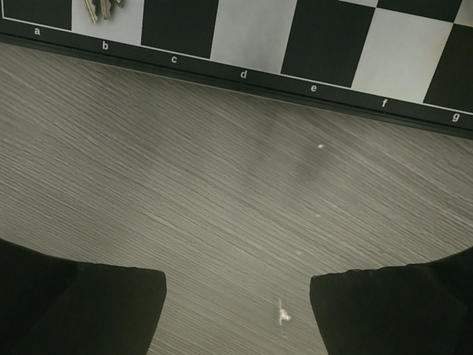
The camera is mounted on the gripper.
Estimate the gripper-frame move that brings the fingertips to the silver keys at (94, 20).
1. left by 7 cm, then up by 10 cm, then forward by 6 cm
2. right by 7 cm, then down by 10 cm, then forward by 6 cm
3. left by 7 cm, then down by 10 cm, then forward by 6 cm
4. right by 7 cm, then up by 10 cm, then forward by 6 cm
1
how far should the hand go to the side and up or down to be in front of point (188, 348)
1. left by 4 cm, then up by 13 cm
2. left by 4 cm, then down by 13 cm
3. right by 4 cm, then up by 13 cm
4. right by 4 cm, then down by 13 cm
2
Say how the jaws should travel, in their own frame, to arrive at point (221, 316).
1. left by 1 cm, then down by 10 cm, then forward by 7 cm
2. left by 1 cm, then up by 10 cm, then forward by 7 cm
1
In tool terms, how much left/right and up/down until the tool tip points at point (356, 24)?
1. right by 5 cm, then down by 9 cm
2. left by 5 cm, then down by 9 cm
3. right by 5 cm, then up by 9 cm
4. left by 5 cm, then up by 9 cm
3
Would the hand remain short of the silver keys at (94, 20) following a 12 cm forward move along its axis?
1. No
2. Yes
1
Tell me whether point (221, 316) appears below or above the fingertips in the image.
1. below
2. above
1
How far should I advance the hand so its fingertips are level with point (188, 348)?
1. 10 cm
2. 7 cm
2
